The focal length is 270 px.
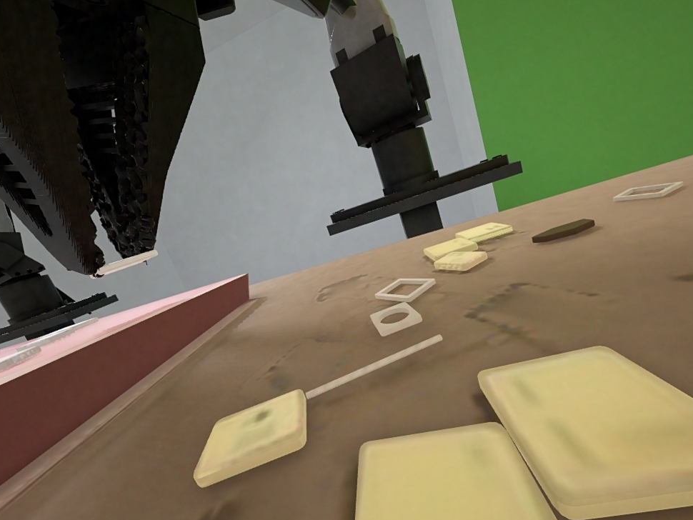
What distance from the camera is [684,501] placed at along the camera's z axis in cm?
1.8

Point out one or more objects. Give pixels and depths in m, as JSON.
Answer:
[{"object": "pink laptop", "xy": [16, 414], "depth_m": 0.051}, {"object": "white square slab", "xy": [103, 270], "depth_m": 0.090}]

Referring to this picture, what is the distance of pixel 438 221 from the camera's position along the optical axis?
31.7 cm

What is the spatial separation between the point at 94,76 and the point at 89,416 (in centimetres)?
9.9

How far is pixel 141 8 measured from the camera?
73 mm

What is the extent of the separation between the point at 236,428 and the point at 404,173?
0.297 m

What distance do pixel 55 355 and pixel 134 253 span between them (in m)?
0.050

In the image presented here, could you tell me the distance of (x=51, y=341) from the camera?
0.100 meters

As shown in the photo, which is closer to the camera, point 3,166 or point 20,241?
point 3,166

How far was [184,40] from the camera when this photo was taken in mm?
83

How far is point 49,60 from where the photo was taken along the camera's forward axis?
6.1cm

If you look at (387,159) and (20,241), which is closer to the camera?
(387,159)

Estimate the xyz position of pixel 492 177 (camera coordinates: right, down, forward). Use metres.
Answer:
(0.150, -0.085, 0.282)

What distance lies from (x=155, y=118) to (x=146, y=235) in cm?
4.0

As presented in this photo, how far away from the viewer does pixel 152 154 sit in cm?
9.0

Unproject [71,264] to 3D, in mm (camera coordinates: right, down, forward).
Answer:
(-90, 1, 90)

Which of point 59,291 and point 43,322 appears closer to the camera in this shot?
point 43,322

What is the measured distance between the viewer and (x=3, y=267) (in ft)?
1.310
